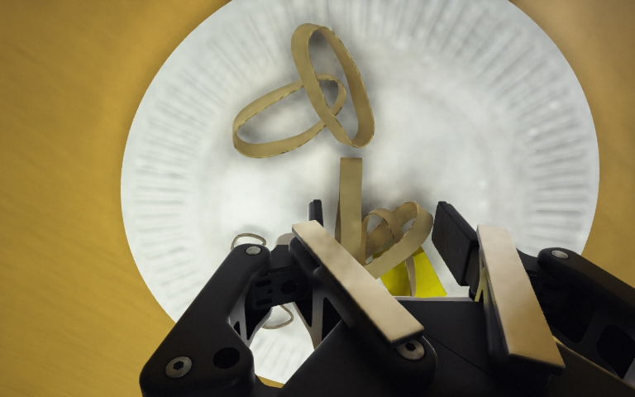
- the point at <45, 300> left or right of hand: Left
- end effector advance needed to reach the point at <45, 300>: 0.7 cm
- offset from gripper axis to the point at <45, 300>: 19.0 cm to the left / 5.7 cm down
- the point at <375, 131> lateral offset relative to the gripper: 0.2 cm to the left
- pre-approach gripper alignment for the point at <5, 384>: 23.7 cm to the left / 12.5 cm down
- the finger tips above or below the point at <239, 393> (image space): Above
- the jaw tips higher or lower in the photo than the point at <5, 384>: Higher
